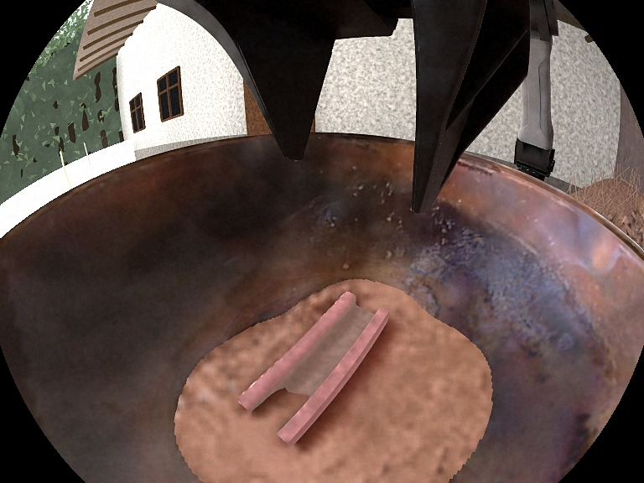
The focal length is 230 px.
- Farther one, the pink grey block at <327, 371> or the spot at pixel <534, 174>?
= spot at pixel <534, 174>
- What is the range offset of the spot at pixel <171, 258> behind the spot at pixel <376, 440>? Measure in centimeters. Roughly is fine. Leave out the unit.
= 9
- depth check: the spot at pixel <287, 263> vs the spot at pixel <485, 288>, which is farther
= spot at pixel <287, 263>
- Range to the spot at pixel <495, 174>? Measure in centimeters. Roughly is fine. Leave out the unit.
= 22
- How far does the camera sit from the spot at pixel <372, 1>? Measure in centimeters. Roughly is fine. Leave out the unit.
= 6
